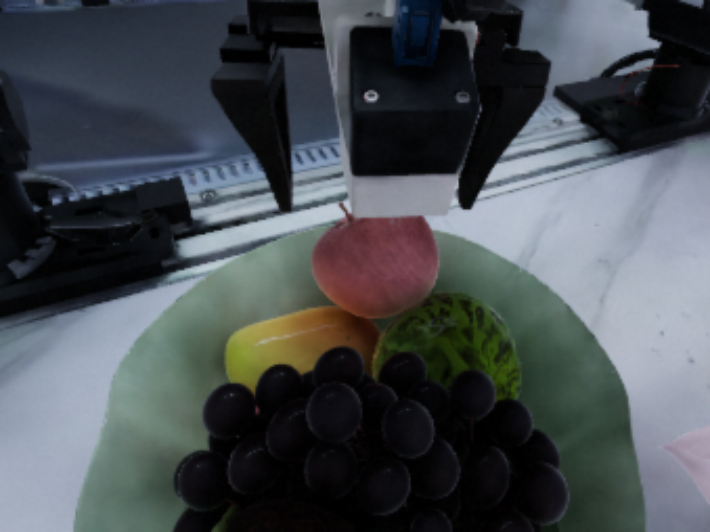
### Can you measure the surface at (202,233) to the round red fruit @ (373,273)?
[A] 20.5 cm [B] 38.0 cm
[A] 20.5 cm

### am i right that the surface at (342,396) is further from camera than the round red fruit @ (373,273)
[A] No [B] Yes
[A] No

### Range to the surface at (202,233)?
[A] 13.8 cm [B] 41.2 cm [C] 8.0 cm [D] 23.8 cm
[B] 41.2 cm

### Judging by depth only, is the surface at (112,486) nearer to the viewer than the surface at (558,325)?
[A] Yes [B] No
[A] Yes

